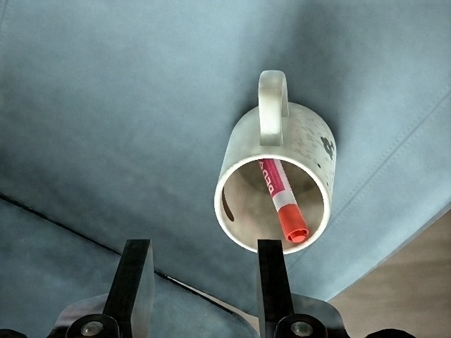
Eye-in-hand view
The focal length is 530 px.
> How much left-right adjustment before the fingers are lined up with the marker located at column 277, row 180? (Unit: centimetres)
It's 4.8 centimetres to the right.
> Pixel column 38, row 61 or pixel column 299, row 236 — which is the hand nearer to?
The closer one is pixel column 299, row 236.
> My fingers vs pixel column 69, row 75: how far apart, left to right? (Unit: centimetres)
13.2 centimetres to the left to line up with pixel column 69, row 75.
> If the gripper moves 37 centimetres in the direction it points, is it still short of the marker located at column 277, row 180, or not? True or false?
false
